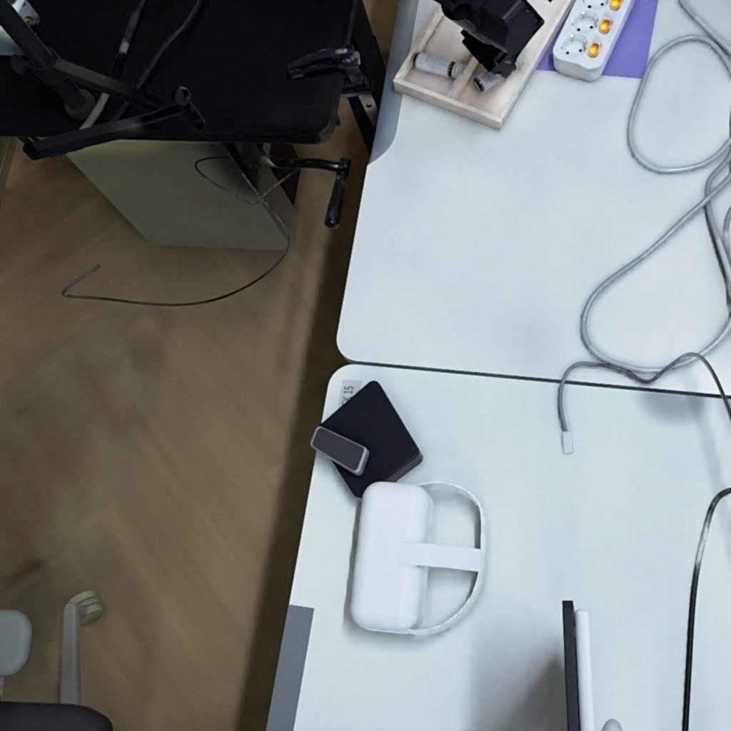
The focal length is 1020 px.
<question>From where this photo was taken, how far away is the headset at pixel column 401, row 589? No need to be exact. Say it as you would aloud.</question>
<answer>one hundred twenty-five centimetres</answer>
<question>distance from camera to the small grey block at pixel column 326, row 438? No need to be exact. Say it as you would aloud.</question>
<answer>one hundred thirty-five centimetres</answer>
<question>In this picture, how far from the camera is pixel column 197, row 714? No need to be exact. Say it as you would aloud.</question>
<answer>two hundred five centimetres</answer>
<question>camera to the white power strip at pixel column 587, row 23 distance pls
No need to be exact. Say it as you would aloud.</question>
<answer>one hundred fifty-two centimetres</answer>
<question>How much further from the lens than the monitor at pixel column 585, row 706 is pixel column 111, row 500? No need to be exact. Say it as you would aloud.</question>
<answer>one hundred forty-two centimetres</answer>
<question>Is the camera more than 500 centimetres away from pixel column 272, row 481? True or false?</question>
<answer>false</answer>
<question>I want the one farther from the camera, pixel column 64, row 514 or pixel column 317, row 679.</question>
<answer>pixel column 64, row 514</answer>
<question>Estimate, in the real 3D scene, the distance from the white power strip at pixel column 587, row 23 to the monitor at pixel column 585, row 706. No need to be exact. Say it as you would aloud.</question>
<answer>one hundred five centimetres</answer>
